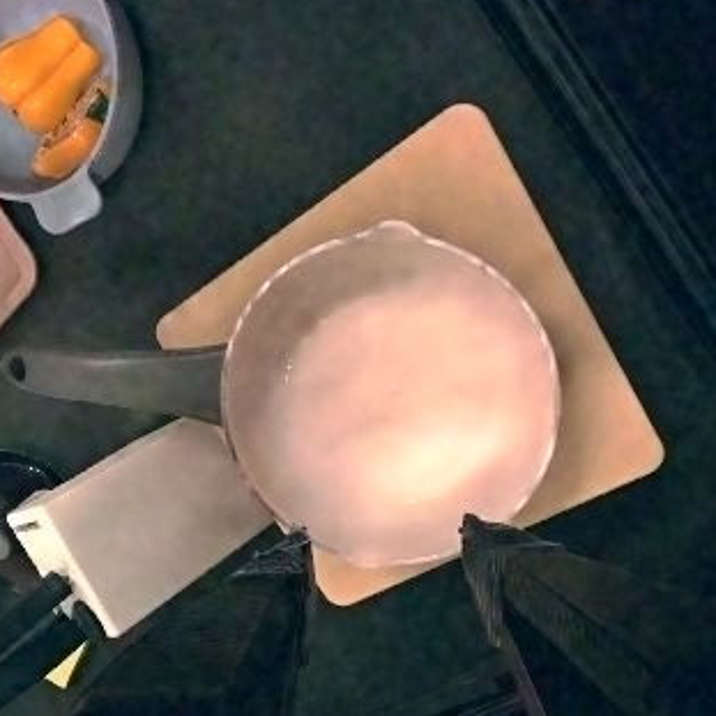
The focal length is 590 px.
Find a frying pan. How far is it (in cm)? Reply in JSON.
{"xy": [438, 424], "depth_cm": 22.5}
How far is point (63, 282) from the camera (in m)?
0.369
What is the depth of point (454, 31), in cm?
28.4
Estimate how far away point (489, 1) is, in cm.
26.2
